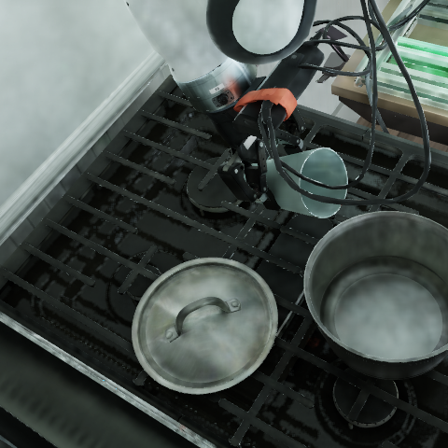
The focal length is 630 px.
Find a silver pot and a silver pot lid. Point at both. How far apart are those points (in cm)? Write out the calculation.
Silver pot: pixel (378, 303), depth ≈ 79.6 cm
Silver pot lid: pixel (206, 346), depth ≈ 79.7 cm
Offset across the image ≈ 22.5 cm
Depth offset = 79.7 - 79.6 = 0.1 cm
Distance = √(offset across the image² + depth offset²) = √(22.5² + 0.1²) = 22.5 cm
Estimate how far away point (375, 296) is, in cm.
80.2
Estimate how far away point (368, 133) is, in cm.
96.6
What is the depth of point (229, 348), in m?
0.79
